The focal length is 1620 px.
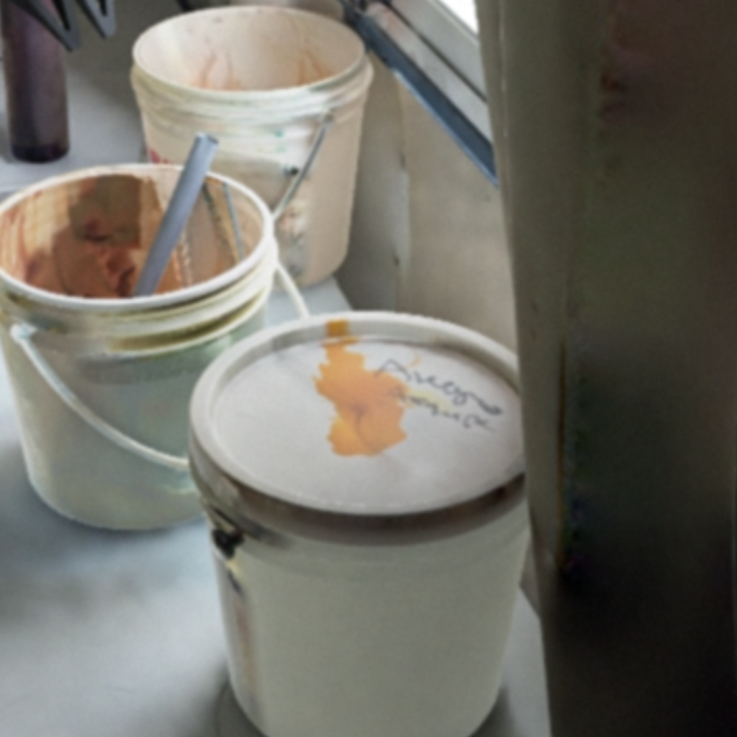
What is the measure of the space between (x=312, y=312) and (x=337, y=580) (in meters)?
0.538

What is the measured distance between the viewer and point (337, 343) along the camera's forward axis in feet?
3.134

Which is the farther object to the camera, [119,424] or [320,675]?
[119,424]

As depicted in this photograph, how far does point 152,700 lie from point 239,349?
8.65 inches

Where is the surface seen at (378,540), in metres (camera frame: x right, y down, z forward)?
(0.005, 0.086, 0.810)

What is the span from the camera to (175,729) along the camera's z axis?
0.947 metres

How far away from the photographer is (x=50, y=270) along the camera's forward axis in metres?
1.148

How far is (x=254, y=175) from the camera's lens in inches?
50.84

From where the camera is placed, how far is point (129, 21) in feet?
6.081

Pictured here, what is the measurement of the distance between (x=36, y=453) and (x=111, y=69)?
752 millimetres

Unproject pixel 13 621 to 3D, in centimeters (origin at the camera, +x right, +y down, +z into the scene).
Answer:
(-22.6, 16.1, 102.0)

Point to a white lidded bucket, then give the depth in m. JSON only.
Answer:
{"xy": [316, 690], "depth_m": 0.889}

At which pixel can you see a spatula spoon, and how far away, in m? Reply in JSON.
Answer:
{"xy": [152, 273], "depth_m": 1.120}

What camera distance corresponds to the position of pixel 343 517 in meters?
0.804

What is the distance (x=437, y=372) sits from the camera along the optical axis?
931 mm

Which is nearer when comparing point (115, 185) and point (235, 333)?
point (235, 333)

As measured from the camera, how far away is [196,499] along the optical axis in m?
1.099

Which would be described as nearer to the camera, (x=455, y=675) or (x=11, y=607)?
(x=455, y=675)

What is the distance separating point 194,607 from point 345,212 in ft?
1.491
